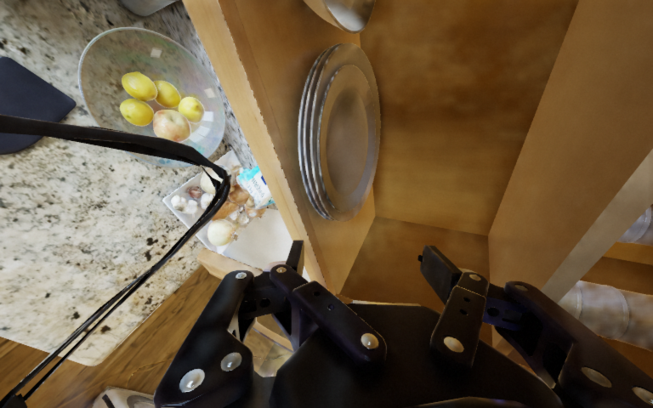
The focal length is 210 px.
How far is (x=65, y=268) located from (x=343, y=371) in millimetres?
704

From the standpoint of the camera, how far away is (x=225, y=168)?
66.9 centimetres

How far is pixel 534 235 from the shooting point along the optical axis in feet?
0.925

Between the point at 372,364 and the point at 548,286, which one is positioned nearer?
the point at 372,364

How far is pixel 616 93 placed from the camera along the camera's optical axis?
17.6 centimetres

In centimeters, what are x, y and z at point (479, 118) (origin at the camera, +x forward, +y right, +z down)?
(39.2, 28.0, -15.7)

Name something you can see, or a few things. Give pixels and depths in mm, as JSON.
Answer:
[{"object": "yellow fruit", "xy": [140, 112], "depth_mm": 486}, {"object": "plate", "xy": [338, 121], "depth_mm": 302}, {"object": "yellow lemon", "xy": [171, 93], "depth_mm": 530}]

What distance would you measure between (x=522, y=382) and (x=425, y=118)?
0.456 meters

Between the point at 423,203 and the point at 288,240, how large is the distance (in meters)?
0.697

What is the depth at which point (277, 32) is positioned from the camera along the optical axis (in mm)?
227

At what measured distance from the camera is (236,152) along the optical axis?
76.0 cm

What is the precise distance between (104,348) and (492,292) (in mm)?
842

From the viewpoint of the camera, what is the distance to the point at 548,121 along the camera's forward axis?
0.297 metres

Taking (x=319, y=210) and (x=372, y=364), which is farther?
(x=319, y=210)

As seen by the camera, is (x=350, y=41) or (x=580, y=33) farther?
(x=350, y=41)

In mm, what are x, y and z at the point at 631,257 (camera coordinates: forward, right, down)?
(422, 602, 105)

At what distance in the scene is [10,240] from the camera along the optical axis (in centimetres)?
39.9

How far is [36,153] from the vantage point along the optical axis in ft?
1.344
